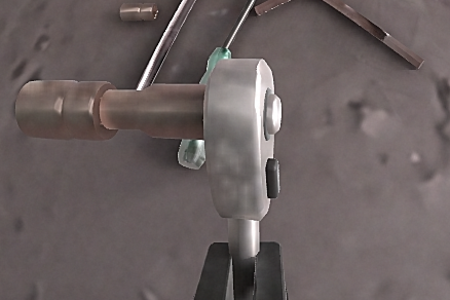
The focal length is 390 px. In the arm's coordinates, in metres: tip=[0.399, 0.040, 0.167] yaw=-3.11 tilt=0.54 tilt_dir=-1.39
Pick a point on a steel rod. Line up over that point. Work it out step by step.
Steel rod: pixel (169, 37)
Spot straight below the gripper: (272, 280)
Offset right in the image ≈ -0.064 m
Offset up in the image ≈ 0.144 m
Image right, in the arm's axes = (cos(yaw), sin(yaw)) = (cos(-3.11), sin(-3.11)) = (-1.000, -0.032)
Image up, in the arm's axes = (-sin(yaw), cos(yaw)) = (0.032, -1.000)
Move = offset right · image right + offset up · image up = -0.064 · (-1.000, -0.032) + 0.144 · (0.032, -1.000) = (0.069, -0.142) m
Goal = tip + move = (0.399, 0.040) + (0.069, -0.142) = (0.468, -0.102) m
Length of the move = √(0.069² + (-0.142)²) = 0.158 m
Lined up already (within 0.02 m)? 0.158 ≥ 0.02, so no
